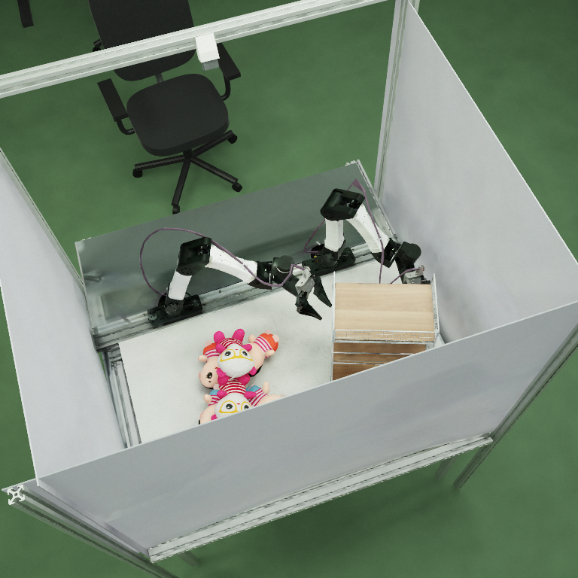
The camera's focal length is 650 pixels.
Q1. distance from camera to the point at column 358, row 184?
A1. Roughly 2.20 meters from the viewpoint.

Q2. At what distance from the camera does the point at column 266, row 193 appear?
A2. It's 2.72 meters away.

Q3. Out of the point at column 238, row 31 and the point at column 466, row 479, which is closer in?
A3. The closer one is the point at column 238, row 31.

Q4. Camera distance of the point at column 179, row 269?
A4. 2.09 meters.

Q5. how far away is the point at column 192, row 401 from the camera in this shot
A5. I'd say 2.29 meters.

